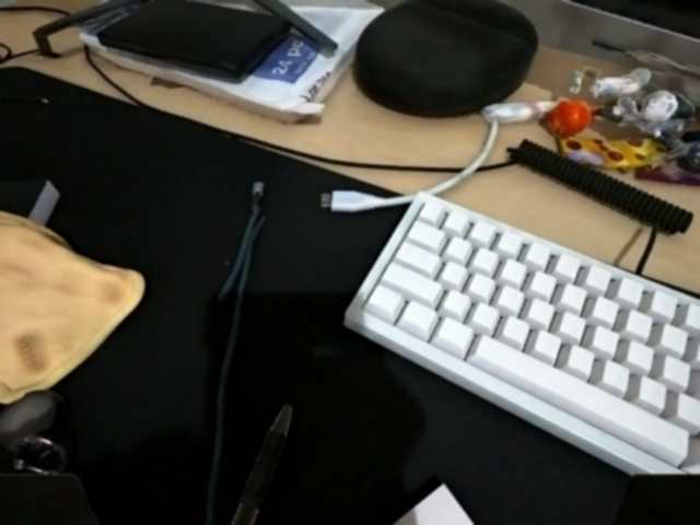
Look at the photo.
Find the depth of point (246, 244). A rough figure will do. Don't use digits.
Answer:
Thirty-two centimetres.
Tell me if the black case near (448, 44) is nearer to the camera than 90 centimetres.
Answer:
Yes.
Can you measure the black case near (448, 44) to the white cable near (354, 202)? A rough figure will do. Don't use digits.
Answer:
Twenty-one centimetres.
Please identify which of the white cable near (354, 202) and point (512, 426) is nearest the camera.
Answer:
Point (512, 426).
Estimate depth: the white keyboard near (532, 301). A rough figure will do. Don't use digits.
Answer:
Twenty-seven centimetres.
How far away from the viewer does point (453, 293) sit? A rough figure will do. Don't use digits.
Answer:
Twenty-seven centimetres.
